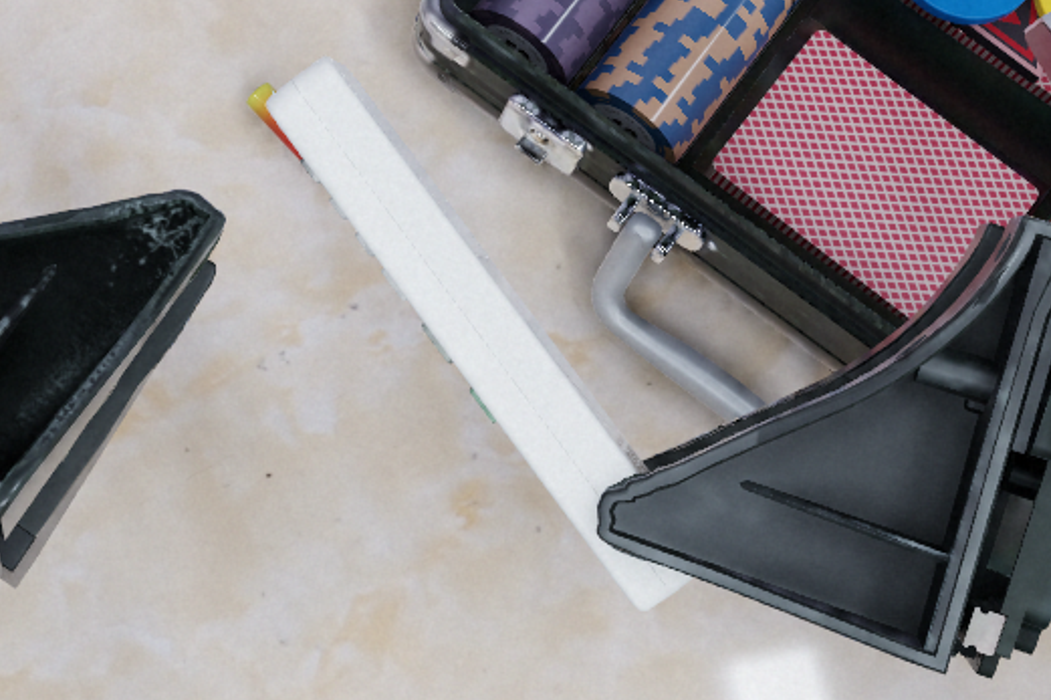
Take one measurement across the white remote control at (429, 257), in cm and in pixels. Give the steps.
Actual span ≈ 14.8 cm
Endpoints: (294, 77), (677, 589)
Apparent span = √((677 − 294)² + (589 − 77)²) = 639 px
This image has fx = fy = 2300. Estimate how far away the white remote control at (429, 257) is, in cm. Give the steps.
Distance from the camera = focal length × actual span ÷ apparent span = 2300 × 14.8 ÷ 639 = 53.3 cm
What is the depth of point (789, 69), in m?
0.75
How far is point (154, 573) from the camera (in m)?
0.70
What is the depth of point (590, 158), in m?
0.73
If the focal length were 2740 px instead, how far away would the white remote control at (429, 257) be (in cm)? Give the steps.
Distance from the camera = focal length × actual span ÷ apparent span = 2740 × 14.8 ÷ 639 = 63.5 cm
